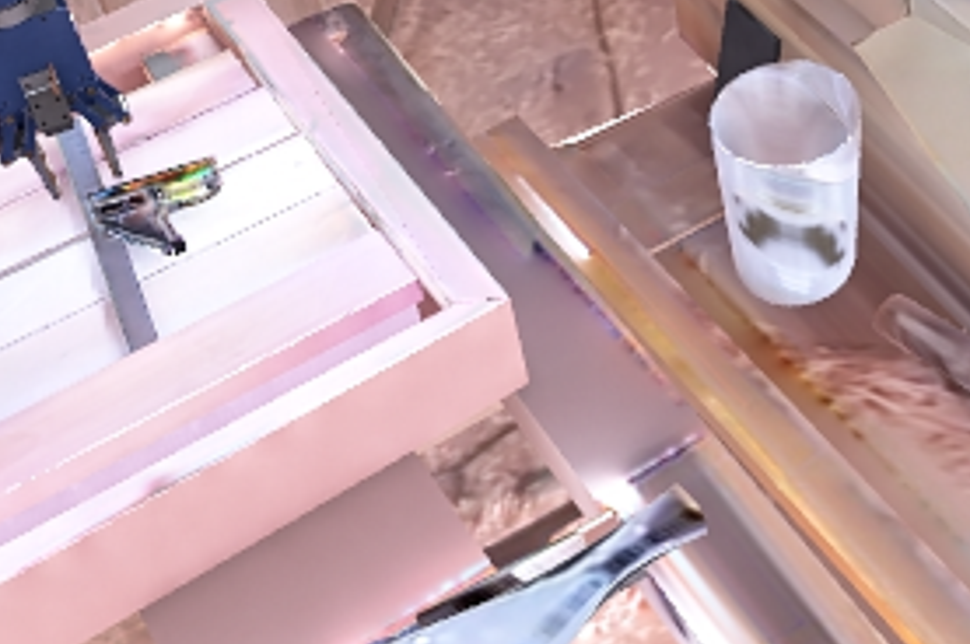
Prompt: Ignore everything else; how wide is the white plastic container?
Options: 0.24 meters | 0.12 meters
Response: 0.12 meters

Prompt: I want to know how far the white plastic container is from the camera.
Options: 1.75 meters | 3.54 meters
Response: 1.75 meters

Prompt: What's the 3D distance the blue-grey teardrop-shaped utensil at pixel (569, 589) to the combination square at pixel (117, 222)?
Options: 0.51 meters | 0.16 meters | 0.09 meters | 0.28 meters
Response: 0.51 meters

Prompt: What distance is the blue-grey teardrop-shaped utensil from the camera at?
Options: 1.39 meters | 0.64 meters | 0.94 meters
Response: 1.39 meters

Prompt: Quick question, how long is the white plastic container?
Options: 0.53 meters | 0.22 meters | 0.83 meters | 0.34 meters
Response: 0.22 meters

